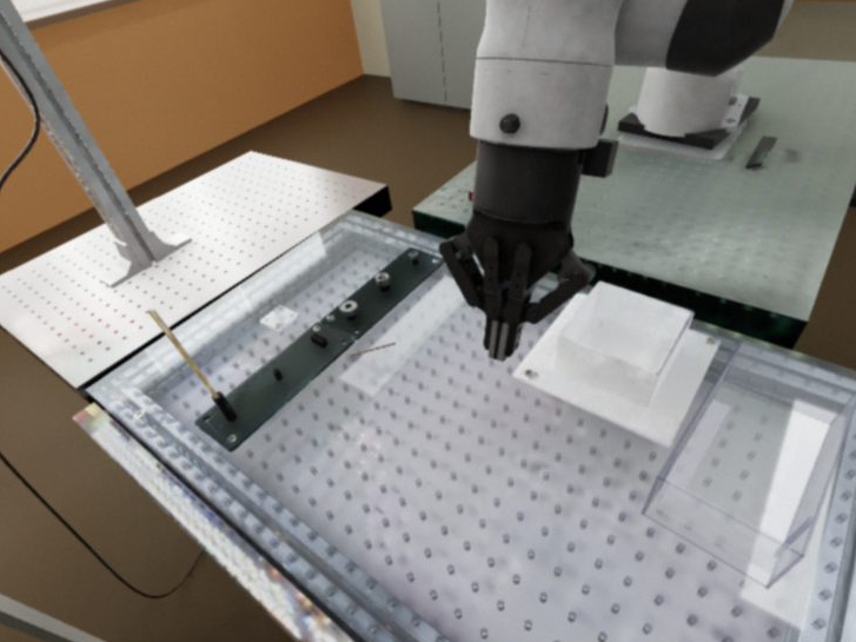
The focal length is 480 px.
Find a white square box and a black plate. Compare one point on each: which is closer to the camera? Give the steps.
White square box: at (652, 381), depth ~ 47.2 cm
Black plate: at (263, 403), depth ~ 56.0 cm
Compare the depths: 47.2 < 56.0
Closer to the camera: white square box
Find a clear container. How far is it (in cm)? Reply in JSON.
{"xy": [772, 455], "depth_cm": 45.1}
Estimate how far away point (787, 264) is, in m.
0.602
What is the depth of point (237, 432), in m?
0.534
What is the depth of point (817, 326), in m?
1.565
